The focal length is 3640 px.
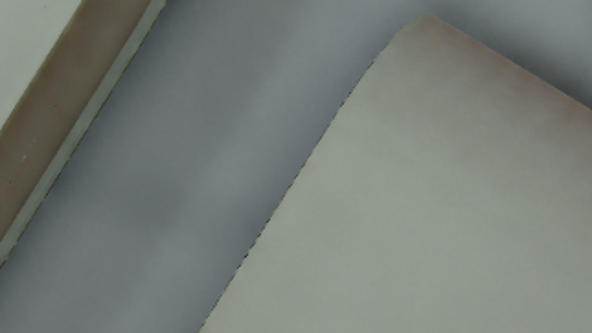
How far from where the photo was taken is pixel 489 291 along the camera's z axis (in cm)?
38.3

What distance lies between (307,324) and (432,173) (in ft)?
0.07

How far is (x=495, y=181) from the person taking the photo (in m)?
0.39

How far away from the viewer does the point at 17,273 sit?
16.85 inches

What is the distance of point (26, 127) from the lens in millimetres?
403

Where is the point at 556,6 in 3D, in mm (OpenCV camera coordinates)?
(30, -19, 425)

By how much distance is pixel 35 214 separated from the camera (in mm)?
429

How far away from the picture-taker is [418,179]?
385mm

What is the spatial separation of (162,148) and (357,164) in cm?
4.8

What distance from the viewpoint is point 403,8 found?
427 millimetres

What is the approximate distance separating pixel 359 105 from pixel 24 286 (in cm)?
5.9

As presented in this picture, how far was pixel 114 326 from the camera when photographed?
1.397ft

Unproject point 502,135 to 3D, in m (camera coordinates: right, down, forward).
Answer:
(0.022, -0.003, 0.388)
